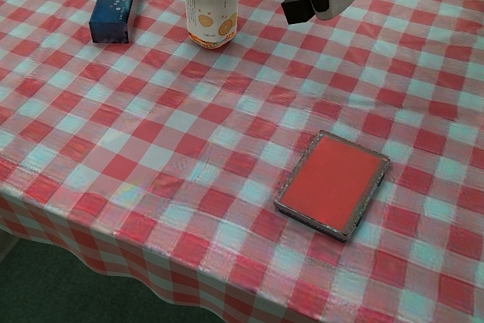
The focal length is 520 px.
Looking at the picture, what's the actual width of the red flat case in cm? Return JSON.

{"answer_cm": 8.4}

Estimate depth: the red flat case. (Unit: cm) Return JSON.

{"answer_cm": 55.8}

